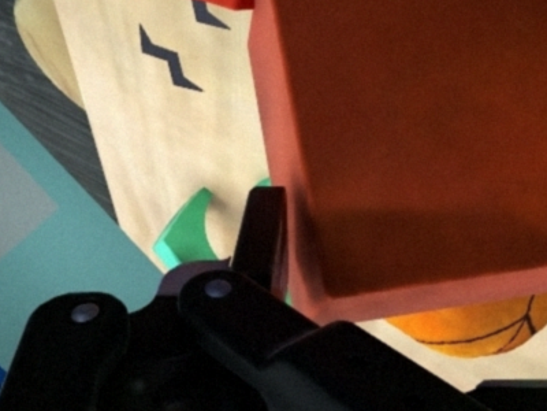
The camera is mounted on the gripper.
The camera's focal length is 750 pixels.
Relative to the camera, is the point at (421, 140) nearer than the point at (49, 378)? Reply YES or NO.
NO
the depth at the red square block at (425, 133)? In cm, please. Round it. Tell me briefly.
Somewhere near 15 centimeters.
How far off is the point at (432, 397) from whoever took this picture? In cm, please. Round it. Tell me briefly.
Somewhere near 8 centimeters.
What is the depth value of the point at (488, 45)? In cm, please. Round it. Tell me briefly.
Looks like 15 centimeters.
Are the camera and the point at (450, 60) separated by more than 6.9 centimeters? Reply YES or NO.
YES
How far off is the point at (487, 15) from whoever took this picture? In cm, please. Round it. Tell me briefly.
Somewhere near 16 centimeters.
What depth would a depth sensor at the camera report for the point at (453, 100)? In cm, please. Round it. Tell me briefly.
Depth: 15 centimeters.
